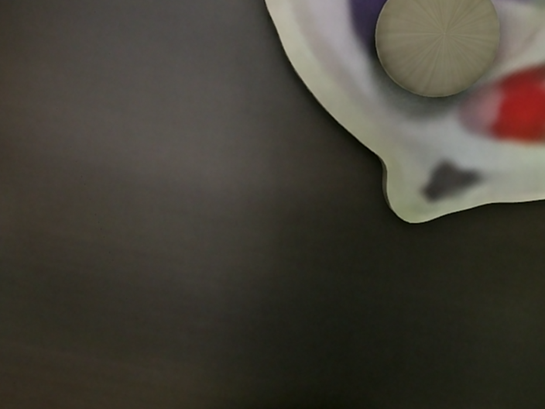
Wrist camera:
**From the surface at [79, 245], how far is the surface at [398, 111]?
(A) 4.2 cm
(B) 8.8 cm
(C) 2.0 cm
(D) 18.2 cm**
A

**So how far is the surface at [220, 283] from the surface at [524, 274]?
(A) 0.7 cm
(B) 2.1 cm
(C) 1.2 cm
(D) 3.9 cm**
D

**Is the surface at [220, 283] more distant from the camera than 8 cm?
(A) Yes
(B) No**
A

